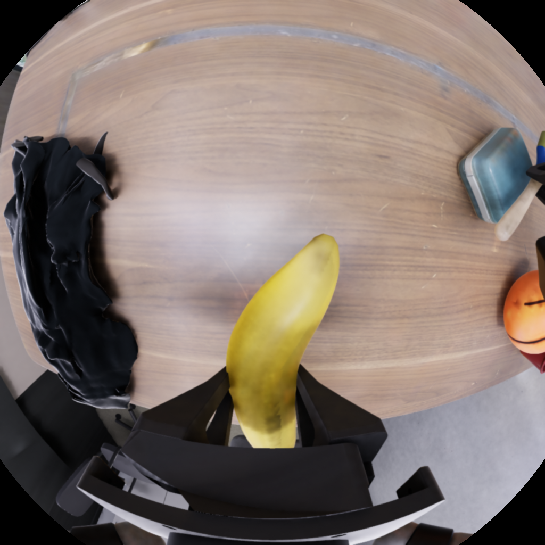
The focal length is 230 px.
**Which is at less depth: the yellow banana at (277, 312) or point (404, 370)? Answer in a sentence.**
Out of the yellow banana at (277, 312) and point (404, 370), closest to the camera is the yellow banana at (277, 312).

**I need the actual distance from the yellow banana at (277, 312) to point (404, 370), not the on-screen one. [cm] Answer in a sentence.**
Measured point to point, the yellow banana at (277, 312) and point (404, 370) are 24.5 cm apart.

**How far off is point (64, 171) from whoever took this picture? [cm] Answer in a sentence.**
In this image, the depth of point (64, 171) is roughly 13.1 cm.

